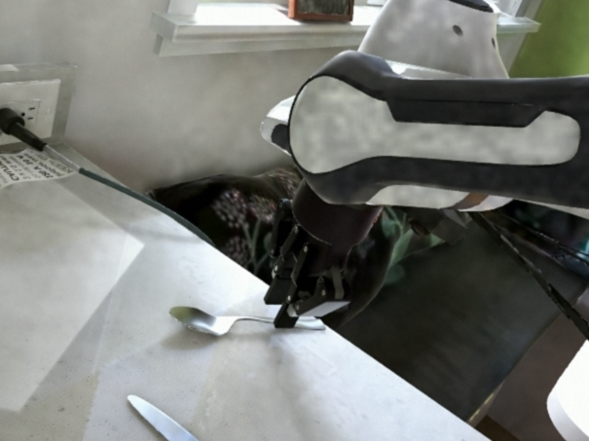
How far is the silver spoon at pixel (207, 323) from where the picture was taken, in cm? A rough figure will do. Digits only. 74
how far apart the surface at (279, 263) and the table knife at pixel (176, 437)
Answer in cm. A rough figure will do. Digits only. 21
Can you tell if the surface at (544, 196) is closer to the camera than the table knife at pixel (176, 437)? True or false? true
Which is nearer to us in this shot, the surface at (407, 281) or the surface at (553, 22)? surface at (407, 281)
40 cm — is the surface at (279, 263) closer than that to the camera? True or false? false
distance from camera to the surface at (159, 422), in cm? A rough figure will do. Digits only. 61
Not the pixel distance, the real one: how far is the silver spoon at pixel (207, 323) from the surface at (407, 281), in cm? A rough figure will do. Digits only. 112
